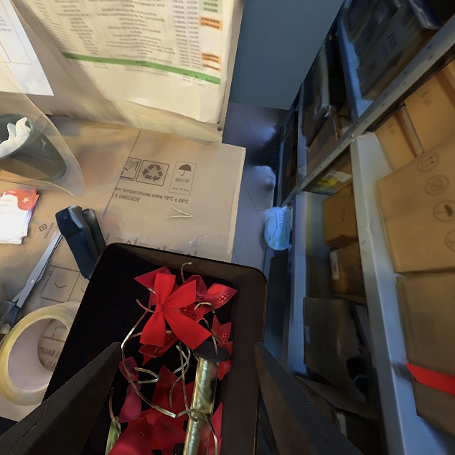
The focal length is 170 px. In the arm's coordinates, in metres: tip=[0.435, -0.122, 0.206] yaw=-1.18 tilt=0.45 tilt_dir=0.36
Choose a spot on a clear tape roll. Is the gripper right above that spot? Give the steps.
Clear tape roll: at (15, 378)
Where the gripper would land: (198, 299)
Gap right in the image ≈ -0.230 m
Gap up in the image ≈ -0.085 m
Image right, in the arm's axes = (cos(yaw), sin(yaw)) = (cos(-1.18), sin(-1.18)) = (0.381, -0.925)
Image up, in the arm's axes = (-sin(yaw), cos(yaw)) = (0.925, 0.381)
Move = gap right · image right + gap up · image up = -0.230 · (0.381, -0.925) + (-0.085) · (0.925, 0.381) = (-0.166, 0.180) m
New position = tip + move = (0.435, -0.122) + (-0.166, 0.180) = (0.269, 0.058) m
Length of the move = √((-0.166)² + 0.180²) = 0.245 m
Lined up (within 0.02 m)? 0.245 ≥ 0.02, so no
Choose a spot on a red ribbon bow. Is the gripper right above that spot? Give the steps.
Red ribbon bow: at (189, 330)
Where the gripper would land: (198, 299)
Gap right in the image ≈ -0.008 m
Gap up in the image ≈ -0.025 m
Image right, in the arm's axes = (cos(yaw), sin(yaw)) = (cos(-1.18), sin(-1.18)) = (0.381, -0.925)
Image up, in the arm's axes = (-sin(yaw), cos(yaw)) = (0.925, 0.381)
Move = gap right · image right + gap up · image up = -0.008 · (0.381, -0.925) + (-0.025) · (0.925, 0.381) = (-0.026, -0.002) m
New position = tip + move = (0.435, -0.122) + (-0.026, -0.002) = (0.409, -0.124) m
Length of the move = √((-0.026)² + (-0.002)²) = 0.026 m
Lined up (within 0.02 m)? 0.026 ≥ 0.02, so no
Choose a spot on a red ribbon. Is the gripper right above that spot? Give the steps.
Red ribbon: at (454, 387)
Where the gripper would land: (198, 299)
Gap right in the image ≈ 0.360 m
Gap up in the image ≈ -0.107 m
Image right, in the arm's axes = (cos(yaw), sin(yaw)) = (cos(-1.18), sin(-1.18)) = (0.381, -0.925)
Image up, in the arm's axes = (-sin(yaw), cos(yaw)) = (0.925, 0.381)
Move = gap right · image right + gap up · image up = 0.360 · (0.381, -0.925) + (-0.107) · (0.925, 0.381) = (0.038, -0.374) m
New position = tip + move = (0.435, -0.122) + (0.038, -0.374) = (0.473, -0.496) m
Length of the move = √(0.038² + (-0.374)²) = 0.376 m
Lined up (within 0.02 m)? 0.376 ≥ 0.02, so no
